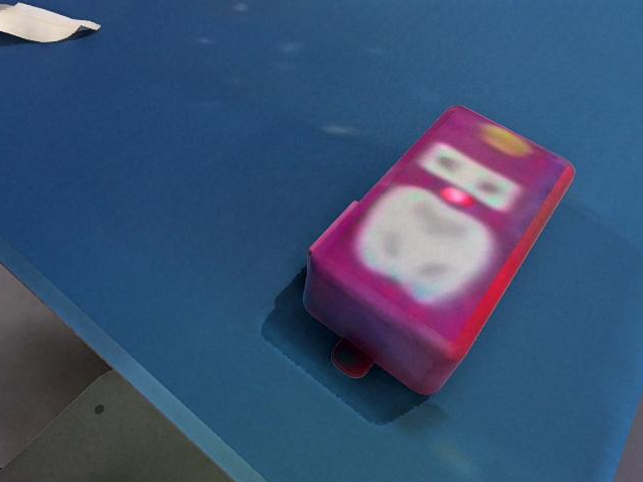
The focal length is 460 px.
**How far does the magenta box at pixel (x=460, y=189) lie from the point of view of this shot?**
The range from the camera to the magenta box at pixel (x=460, y=189) is 16.0 cm.

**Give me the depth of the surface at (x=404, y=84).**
The estimated depth of the surface at (x=404, y=84) from the camera is 24.4 cm.

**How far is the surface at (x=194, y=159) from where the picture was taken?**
In this image, the depth of the surface at (x=194, y=159) is roughly 20.7 cm.

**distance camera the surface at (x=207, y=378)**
The depth of the surface at (x=207, y=378) is 15.5 cm.

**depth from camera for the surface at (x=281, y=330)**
The distance from the camera to the surface at (x=281, y=330) is 16.6 cm.

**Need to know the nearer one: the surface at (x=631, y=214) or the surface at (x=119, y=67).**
Comparing the surface at (x=631, y=214) and the surface at (x=119, y=67), the smaller distance from the camera belongs to the surface at (x=631, y=214).

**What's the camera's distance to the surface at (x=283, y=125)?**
In camera coordinates, the surface at (x=283, y=125) has a depth of 22.2 cm.

